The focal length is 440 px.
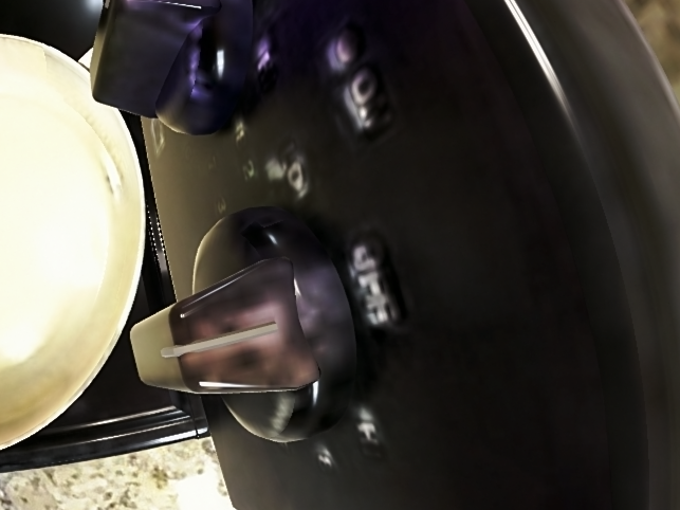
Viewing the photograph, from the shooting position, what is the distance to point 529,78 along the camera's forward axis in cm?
4.4

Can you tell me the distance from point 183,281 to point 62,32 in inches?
12.23

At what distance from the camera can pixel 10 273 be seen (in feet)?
0.76

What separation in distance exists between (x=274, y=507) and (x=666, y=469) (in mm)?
103

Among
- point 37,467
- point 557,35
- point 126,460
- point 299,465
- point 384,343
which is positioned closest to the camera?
point 557,35

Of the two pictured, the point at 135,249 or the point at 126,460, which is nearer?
the point at 135,249

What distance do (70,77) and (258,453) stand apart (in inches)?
10.78

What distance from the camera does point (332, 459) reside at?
8.5 centimetres

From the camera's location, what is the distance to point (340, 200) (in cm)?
7.2

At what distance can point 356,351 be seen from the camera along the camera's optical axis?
7.4cm

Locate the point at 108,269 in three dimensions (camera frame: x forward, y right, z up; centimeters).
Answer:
(25.8, -15.0, -1.1)

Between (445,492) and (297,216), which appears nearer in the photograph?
(445,492)

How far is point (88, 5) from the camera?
0.994 ft

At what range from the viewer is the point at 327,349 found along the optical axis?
71 millimetres

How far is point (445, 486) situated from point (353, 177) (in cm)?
5.1

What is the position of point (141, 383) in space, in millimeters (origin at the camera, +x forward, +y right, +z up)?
(268, -132, -89)

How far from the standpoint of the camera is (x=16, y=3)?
0.28 meters

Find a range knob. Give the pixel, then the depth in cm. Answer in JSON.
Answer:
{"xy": [283, 296], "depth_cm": 6.9}
